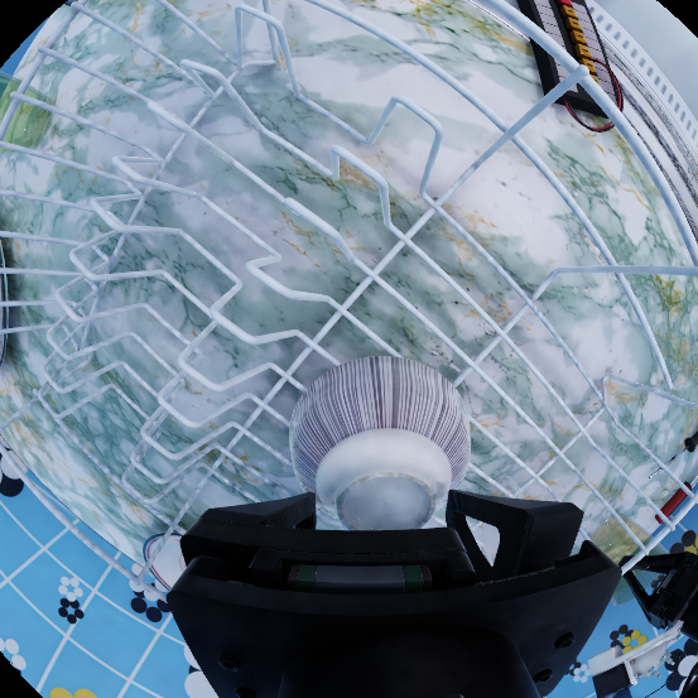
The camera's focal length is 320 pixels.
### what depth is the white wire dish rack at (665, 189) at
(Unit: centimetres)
The depth is 6.1 cm.

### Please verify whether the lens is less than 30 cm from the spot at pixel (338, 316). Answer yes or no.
yes

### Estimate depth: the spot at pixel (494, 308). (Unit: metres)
0.193 m from the camera.

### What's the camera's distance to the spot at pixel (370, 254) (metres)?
Maybe 0.188 m.

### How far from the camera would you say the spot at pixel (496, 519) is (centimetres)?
The camera is 8.8 cm from the spot at pixel (496, 519).

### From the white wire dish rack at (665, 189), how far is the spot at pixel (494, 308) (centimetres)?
Approximately 13.6 cm.

